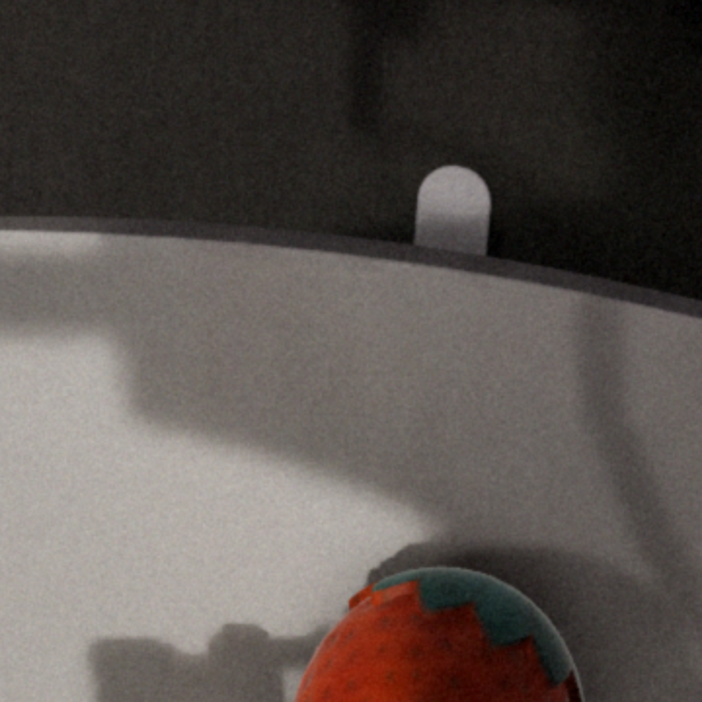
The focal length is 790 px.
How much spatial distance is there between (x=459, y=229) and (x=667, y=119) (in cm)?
25.3

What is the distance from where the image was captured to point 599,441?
0.416ft

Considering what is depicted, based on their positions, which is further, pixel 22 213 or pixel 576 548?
pixel 22 213

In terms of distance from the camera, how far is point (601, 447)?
5.00 inches

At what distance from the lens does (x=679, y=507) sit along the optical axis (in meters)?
0.127

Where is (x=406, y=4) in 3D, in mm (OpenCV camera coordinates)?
(61, -362, 810)

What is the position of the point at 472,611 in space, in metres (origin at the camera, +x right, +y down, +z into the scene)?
(0.018, 0.037, 0.114)

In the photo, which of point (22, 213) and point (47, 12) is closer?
point (47, 12)

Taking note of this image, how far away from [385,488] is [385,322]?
1.13 inches

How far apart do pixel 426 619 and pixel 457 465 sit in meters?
0.027

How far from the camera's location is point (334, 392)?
0.133 meters

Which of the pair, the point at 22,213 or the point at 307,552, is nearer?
the point at 307,552

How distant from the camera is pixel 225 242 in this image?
5.13 inches

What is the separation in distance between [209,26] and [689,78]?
0.508 metres

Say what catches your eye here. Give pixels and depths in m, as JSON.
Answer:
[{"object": "red toy fruit", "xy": [470, 701], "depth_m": 0.105}]

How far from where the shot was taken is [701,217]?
80.4cm

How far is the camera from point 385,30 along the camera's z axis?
82.0 centimetres

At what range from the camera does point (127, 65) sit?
34.63 inches
